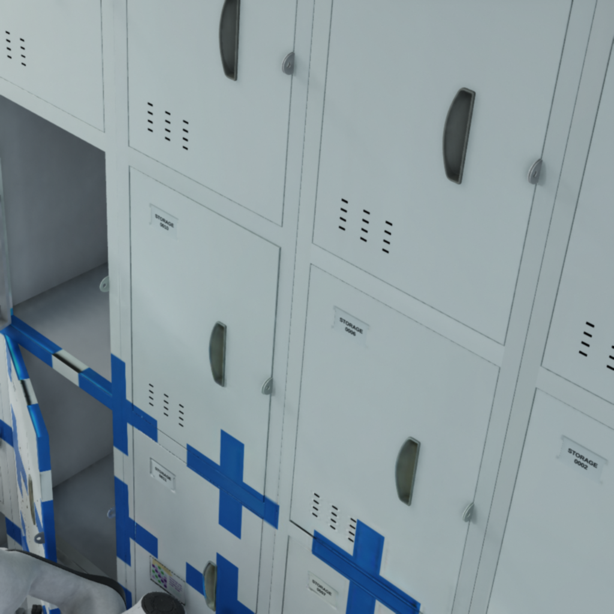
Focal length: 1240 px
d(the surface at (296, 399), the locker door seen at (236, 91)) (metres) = 0.44
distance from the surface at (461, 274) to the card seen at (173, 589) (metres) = 1.01
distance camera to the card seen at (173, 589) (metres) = 2.18
